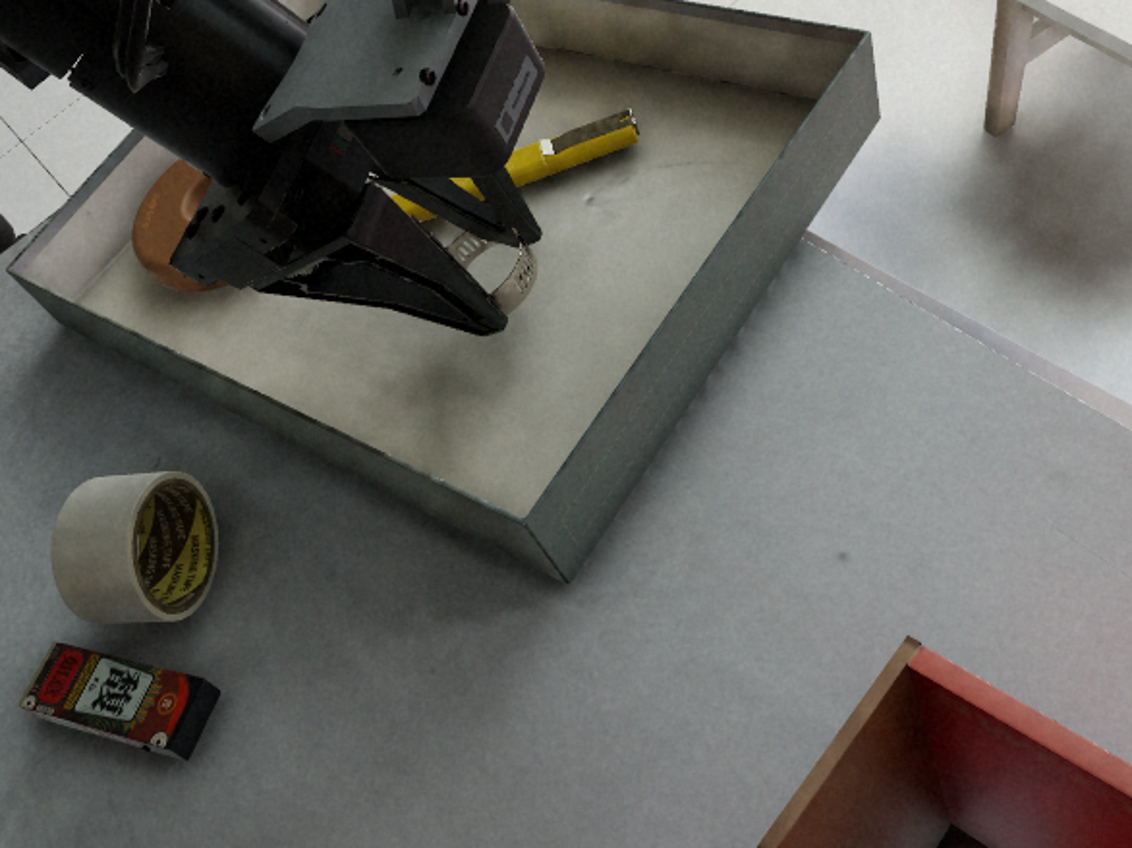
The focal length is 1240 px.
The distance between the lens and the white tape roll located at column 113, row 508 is 40 centimetres.
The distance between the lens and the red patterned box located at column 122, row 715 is 40 centimetres.
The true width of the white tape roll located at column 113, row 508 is 6 centimetres.
